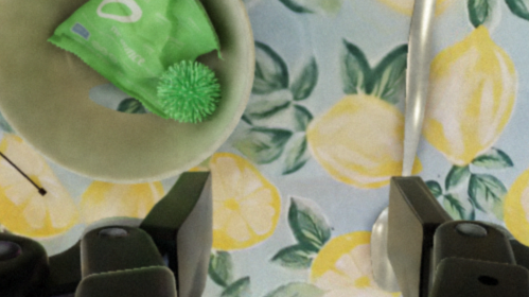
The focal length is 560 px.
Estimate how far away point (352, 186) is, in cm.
39.6
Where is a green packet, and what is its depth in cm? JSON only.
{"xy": [146, 16], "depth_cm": 32.1}
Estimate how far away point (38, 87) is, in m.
0.33
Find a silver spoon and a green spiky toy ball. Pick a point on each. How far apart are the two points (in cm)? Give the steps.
Silver spoon: at (424, 32), depth ≈ 36.4 cm
Green spiky toy ball: at (188, 82), depth ≈ 31.8 cm
Difference in the image plane ≈ 15.1 cm
Depth difference = 36.4 − 31.8 = 4.6 cm
Distance = √(difference in the image plane² + depth difference²) = √(15.1² + 4.6²) = 15.8 cm
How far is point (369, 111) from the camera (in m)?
0.38
